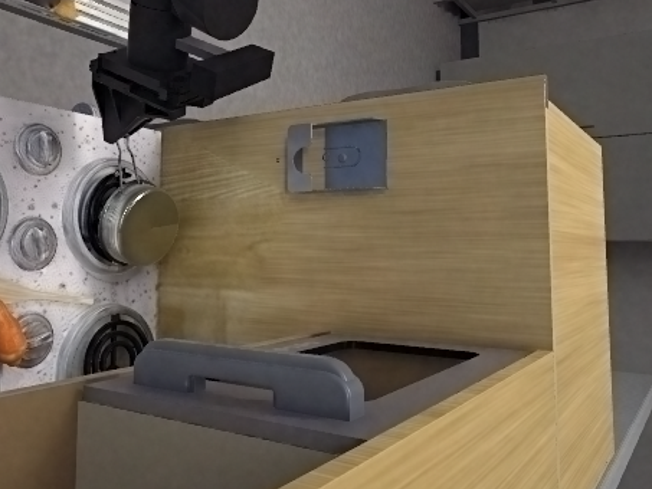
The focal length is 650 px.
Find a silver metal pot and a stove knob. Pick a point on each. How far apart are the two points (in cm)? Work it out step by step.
Silver metal pot: pixel (124, 226), depth ≈ 67.4 cm
Stove knob: pixel (48, 151), depth ≈ 64.8 cm
Offset in the image plane ≈ 10.4 cm
Depth offset = 67.4 - 64.8 = 2.6 cm
Straight-line distance = √(offset in the image plane² + depth offset²) = √(10.4² + 2.6²) = 10.7 cm
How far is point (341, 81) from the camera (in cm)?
250.4
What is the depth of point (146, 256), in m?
0.71
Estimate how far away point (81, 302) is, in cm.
69.2
